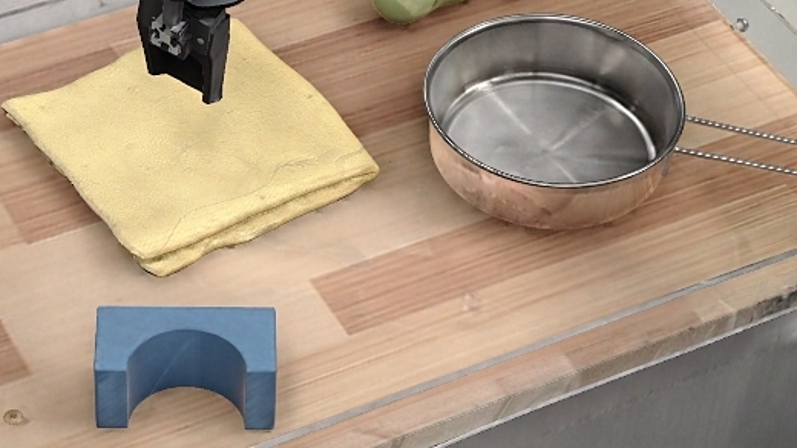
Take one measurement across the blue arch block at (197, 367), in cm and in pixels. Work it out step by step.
True size: about 6.1 cm
Edges: (93, 366), (277, 368)
Size in pixels = sqrt((277 - 93)^2 + (368 - 366)^2) = 184 px
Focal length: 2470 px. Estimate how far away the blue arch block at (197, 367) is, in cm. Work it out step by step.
Depth = focal length * true size / size in pixels = 2470 * 6.1 / 184 = 81.9 cm
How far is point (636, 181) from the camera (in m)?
0.91
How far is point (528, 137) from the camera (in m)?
0.95
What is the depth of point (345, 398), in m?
0.85
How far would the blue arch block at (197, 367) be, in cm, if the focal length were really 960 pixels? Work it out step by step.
Depth = focal length * true size / size in pixels = 960 * 6.1 / 184 = 31.8 cm
